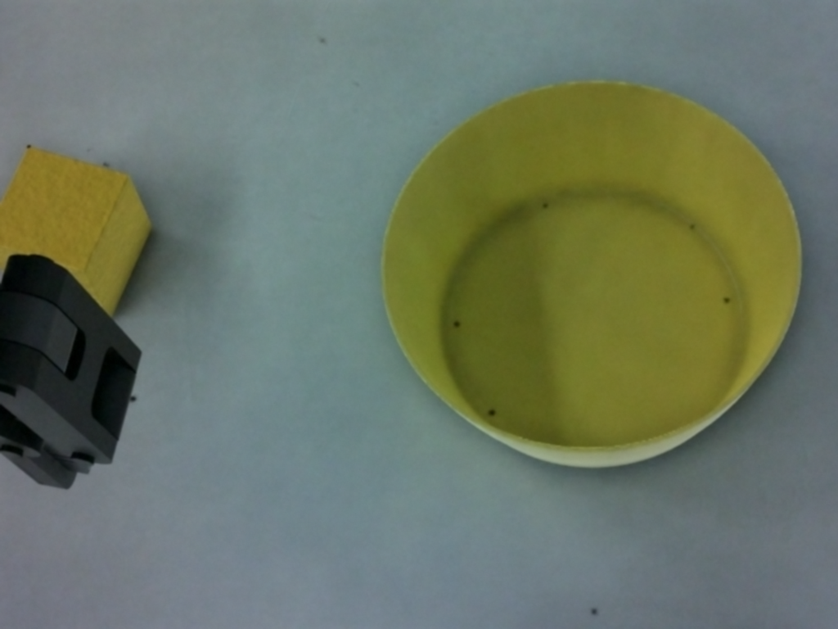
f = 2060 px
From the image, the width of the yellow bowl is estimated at 11.5 cm.
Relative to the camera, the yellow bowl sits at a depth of 63.5 cm.
